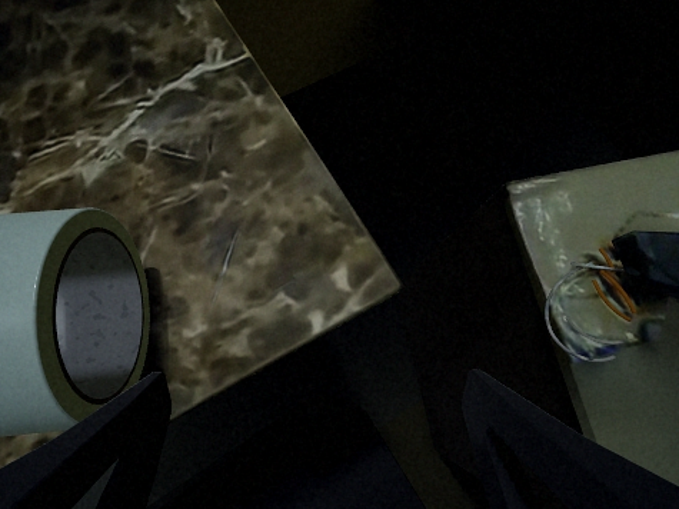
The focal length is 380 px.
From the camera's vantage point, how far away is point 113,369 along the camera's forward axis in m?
0.192

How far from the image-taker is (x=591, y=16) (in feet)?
3.510

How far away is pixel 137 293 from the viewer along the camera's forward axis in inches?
8.25

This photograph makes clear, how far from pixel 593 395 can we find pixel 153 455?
1.410ft

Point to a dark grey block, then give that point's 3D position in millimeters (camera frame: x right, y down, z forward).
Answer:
(665, 253), at (331, -1, 407)

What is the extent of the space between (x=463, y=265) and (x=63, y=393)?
1.788 feet

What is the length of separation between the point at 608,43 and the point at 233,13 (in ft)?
3.242

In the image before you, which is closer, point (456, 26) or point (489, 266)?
point (489, 266)

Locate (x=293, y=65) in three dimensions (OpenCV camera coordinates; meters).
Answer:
(-0.132, -0.536, 1.065)

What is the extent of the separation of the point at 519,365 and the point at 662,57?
3.197ft

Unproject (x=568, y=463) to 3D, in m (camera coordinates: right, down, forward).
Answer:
(0.039, 0.036, 0.068)

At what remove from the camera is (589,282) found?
0.425 metres

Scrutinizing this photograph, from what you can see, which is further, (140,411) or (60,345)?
(60,345)

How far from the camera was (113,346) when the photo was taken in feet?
0.662

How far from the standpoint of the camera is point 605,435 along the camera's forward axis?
380mm

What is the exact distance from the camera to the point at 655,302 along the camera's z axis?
424 mm

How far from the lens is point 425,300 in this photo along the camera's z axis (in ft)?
2.612

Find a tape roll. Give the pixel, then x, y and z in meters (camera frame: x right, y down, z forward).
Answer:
(59, 313), at (-0.159, 0.034, 0.205)

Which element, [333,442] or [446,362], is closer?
[333,442]
